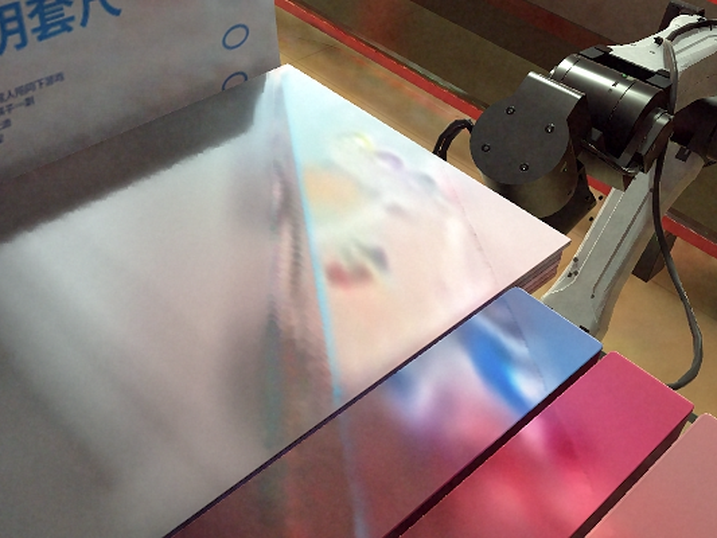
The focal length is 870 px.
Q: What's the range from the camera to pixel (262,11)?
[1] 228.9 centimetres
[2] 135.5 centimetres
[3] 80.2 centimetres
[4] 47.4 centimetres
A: [4] 47.4 centimetres
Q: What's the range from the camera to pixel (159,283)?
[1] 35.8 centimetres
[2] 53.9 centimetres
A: [1] 35.8 centimetres
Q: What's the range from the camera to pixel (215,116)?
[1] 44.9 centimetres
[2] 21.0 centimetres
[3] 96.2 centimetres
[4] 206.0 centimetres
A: [1] 44.9 centimetres
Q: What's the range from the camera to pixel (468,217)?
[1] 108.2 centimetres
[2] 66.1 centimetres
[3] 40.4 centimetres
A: [3] 40.4 centimetres
